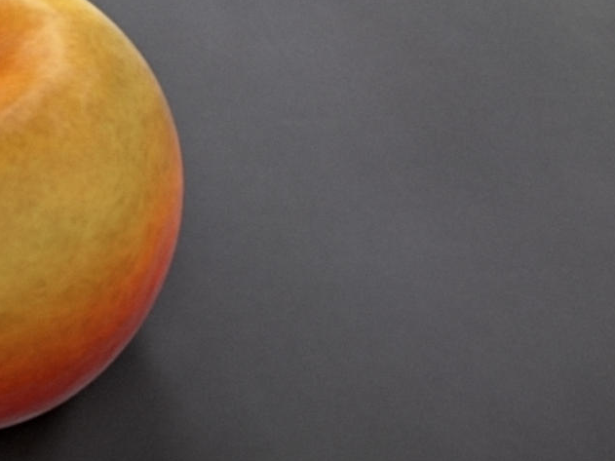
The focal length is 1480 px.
camera to point (370, 409) distance pls
I need it in mm. Format: JSON
Answer:
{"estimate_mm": 251}
What depth would a depth sensor at the camera report for point (173, 103)? I need it in mm. Format: JSON
Answer:
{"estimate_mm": 291}
What is the distance between the camera and point (229, 57)? I need it in mm. Format: JSON
Answer:
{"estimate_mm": 303}
Work out which of point (267, 366) and point (608, 192) is closer to the camera. Format: JSON
Answer:
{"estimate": "point (267, 366)"}
What's the distance from my viewpoint to point (310, 433)? I need it in mm. Format: JSON
Answer:
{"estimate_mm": 246}
depth from camera for point (430, 114)
I need it in mm. Format: JSON
Answer:
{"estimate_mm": 301}
How far does point (370, 409) sit from point (430, 114)? I need it in mm. Format: JSON
Answer:
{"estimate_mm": 75}
